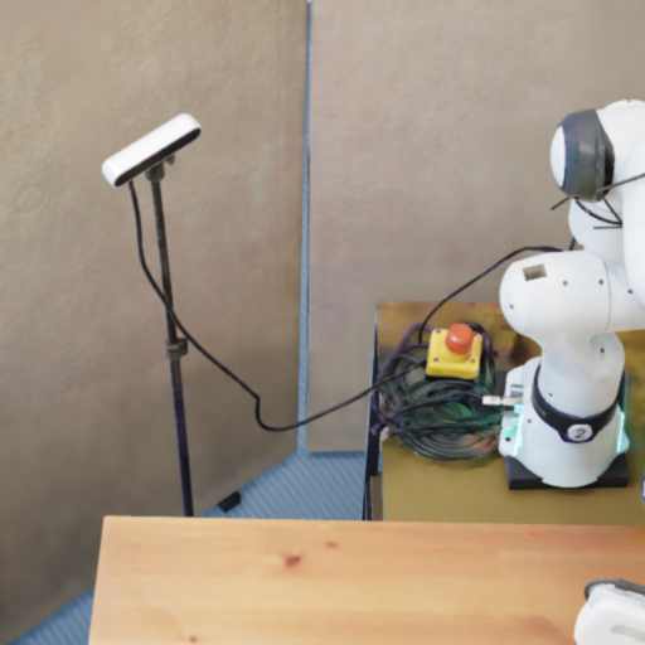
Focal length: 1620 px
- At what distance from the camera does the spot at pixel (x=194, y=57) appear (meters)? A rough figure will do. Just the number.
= 2.2
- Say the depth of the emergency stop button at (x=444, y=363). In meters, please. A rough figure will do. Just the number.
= 2.4
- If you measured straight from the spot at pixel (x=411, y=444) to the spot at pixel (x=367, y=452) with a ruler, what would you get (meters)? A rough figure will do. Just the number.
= 0.5
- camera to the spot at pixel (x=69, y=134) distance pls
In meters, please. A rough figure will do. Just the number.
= 2.1
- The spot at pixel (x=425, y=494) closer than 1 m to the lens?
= No
